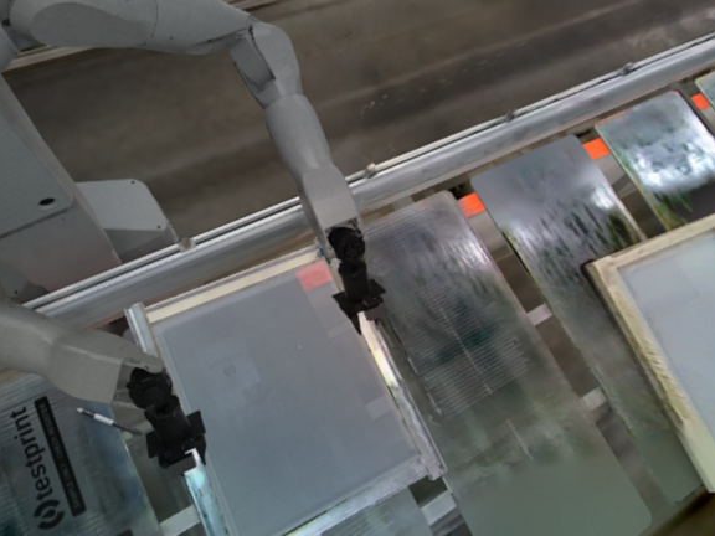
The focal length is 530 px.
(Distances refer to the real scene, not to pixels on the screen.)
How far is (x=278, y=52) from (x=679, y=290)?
46.78 inches

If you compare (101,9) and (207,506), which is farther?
(207,506)

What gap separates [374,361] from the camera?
46.48 inches

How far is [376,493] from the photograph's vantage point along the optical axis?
107.2 cm

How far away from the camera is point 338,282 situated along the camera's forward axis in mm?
1226

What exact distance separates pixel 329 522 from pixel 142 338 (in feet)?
1.762

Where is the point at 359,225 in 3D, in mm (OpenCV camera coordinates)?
(5, -87, 1081)

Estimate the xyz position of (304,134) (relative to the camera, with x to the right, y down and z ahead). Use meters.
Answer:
(-0.104, -0.265, 1.062)

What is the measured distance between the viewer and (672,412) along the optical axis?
1.245m

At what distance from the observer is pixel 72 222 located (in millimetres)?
1129

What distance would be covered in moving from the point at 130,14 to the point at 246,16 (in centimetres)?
28.2

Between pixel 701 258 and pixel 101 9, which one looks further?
pixel 701 258

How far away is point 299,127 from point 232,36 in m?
0.208

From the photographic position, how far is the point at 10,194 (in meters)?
0.875

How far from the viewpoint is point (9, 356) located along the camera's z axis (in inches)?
36.55

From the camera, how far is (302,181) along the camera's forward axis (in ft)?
3.488

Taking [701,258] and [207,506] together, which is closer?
[207,506]

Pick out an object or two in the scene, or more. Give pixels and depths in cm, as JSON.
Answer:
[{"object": "wooden framed screen", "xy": [697, 346], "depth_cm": 133.5}]
